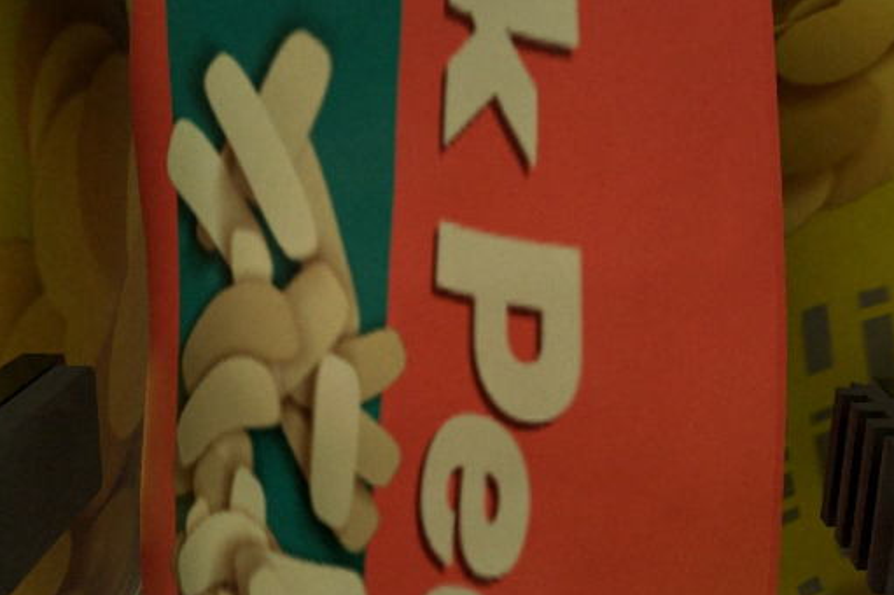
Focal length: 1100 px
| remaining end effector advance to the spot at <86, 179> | 3.1 cm |
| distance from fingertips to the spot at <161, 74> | 4.2 cm |
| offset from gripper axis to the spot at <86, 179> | 4.2 cm to the left, 1.9 cm up |
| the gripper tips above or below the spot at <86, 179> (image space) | below |
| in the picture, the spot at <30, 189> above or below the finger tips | above |
